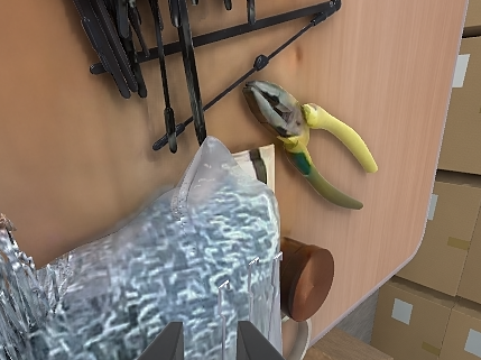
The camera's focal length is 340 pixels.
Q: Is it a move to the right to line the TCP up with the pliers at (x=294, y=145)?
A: yes
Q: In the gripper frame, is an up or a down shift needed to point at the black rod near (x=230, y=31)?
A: Shift up.
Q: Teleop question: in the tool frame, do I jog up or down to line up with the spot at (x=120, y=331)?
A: Shift down.
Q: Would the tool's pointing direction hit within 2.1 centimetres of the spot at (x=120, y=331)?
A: no
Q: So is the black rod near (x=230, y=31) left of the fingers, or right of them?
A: The black rod near (x=230, y=31)? right.
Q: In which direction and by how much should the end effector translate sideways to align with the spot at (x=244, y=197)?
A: Should be 1.6 centimetres right.
